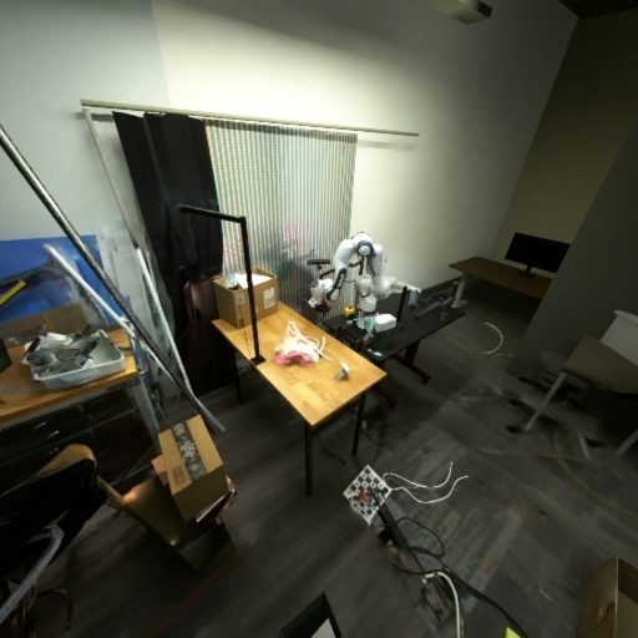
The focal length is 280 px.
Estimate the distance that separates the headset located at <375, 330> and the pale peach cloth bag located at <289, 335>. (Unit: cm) 60cm
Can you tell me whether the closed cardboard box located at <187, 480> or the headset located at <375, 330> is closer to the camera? the closed cardboard box
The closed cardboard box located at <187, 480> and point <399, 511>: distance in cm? 141cm
